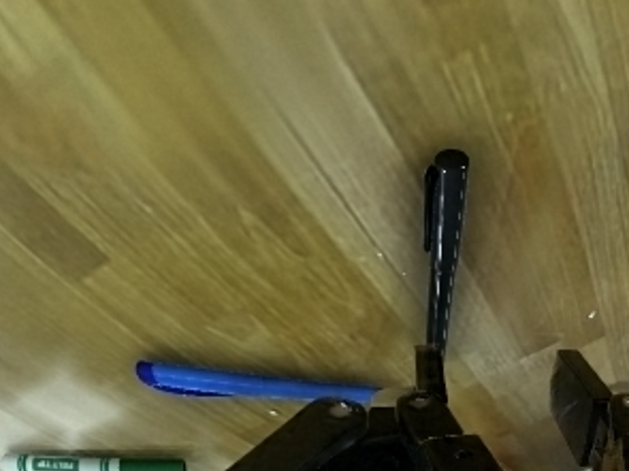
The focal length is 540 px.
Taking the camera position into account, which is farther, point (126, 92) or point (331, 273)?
point (331, 273)

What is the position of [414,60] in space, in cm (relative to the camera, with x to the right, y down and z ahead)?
(3.1, -5.6, 16.3)

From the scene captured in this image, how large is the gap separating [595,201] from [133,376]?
241 millimetres

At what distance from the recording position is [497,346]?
274 millimetres

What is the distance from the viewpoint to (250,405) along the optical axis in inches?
11.46

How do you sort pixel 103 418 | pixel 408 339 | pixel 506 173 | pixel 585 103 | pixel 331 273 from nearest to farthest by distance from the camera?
pixel 585 103 < pixel 506 173 < pixel 331 273 < pixel 408 339 < pixel 103 418

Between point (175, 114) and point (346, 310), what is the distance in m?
0.119

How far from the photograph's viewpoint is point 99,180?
0.185 metres

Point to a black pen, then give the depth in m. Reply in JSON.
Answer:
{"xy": [440, 337], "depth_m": 0.243}

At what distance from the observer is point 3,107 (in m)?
0.161

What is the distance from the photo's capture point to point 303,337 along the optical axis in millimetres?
253

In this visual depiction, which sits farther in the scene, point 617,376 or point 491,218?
point 617,376

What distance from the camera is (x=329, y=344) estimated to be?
0.258m

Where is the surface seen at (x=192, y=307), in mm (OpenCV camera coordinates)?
(-54, 32, 233)

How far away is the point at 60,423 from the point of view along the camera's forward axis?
0.969ft

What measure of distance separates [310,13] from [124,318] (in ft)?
0.518

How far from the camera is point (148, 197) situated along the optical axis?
19.2 cm

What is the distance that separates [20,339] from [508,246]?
0.786ft
